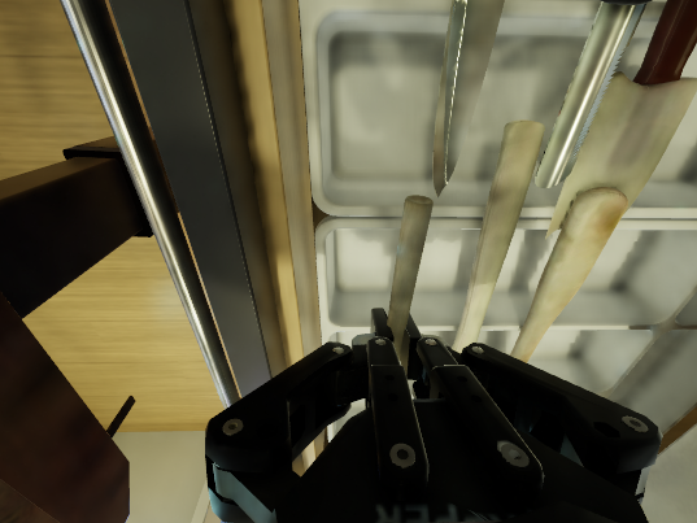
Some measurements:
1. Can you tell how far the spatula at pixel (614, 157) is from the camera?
The camera is separated from the spatula at pixel (614, 157) by 14.9 centimetres.
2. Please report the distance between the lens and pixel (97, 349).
The distance between the lens and pixel (97, 349) is 142.3 centimetres.
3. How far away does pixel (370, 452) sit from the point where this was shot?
In camera coordinates, pixel (370, 452) has a depth of 7.6 centimetres.
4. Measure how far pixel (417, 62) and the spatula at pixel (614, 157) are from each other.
The vector from pixel (417, 62) to the spatula at pixel (614, 157) has a length of 11.8 centimetres.
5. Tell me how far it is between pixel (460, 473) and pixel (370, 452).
distance from pixel (460, 473) to pixel (370, 452) is roughly 2.2 centimetres
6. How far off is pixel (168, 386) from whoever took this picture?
The scene depth at pixel (168, 386) is 157.2 centimetres.
